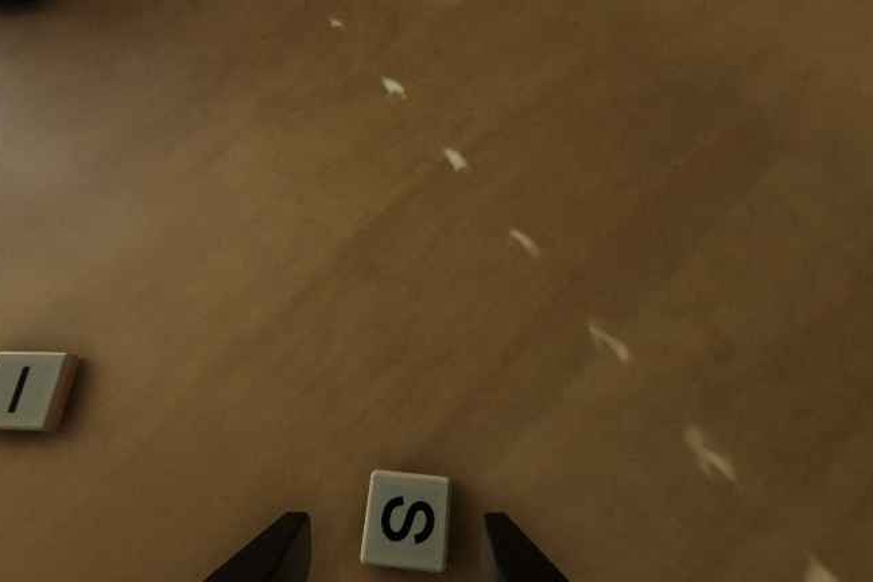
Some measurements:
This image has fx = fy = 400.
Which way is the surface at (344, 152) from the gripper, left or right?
Left

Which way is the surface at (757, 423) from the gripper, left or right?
Right

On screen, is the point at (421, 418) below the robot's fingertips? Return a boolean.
False

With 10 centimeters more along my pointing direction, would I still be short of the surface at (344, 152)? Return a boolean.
False

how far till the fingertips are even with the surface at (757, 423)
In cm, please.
Around 2.8 centimeters

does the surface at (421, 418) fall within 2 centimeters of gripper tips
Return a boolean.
False

